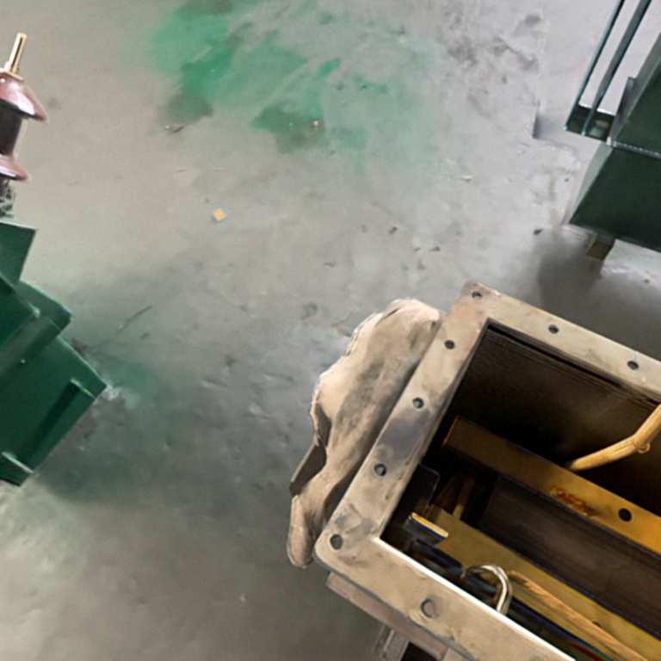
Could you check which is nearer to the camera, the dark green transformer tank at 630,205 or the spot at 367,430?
The spot at 367,430.
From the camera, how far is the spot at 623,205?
148.4 cm.
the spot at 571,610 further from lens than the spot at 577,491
No.
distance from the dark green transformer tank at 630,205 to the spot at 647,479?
105.6 cm.
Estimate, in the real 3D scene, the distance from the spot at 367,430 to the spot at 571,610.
28.0 cm.
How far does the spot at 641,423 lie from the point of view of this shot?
59.6 cm.
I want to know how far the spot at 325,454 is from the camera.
72.3 cm.
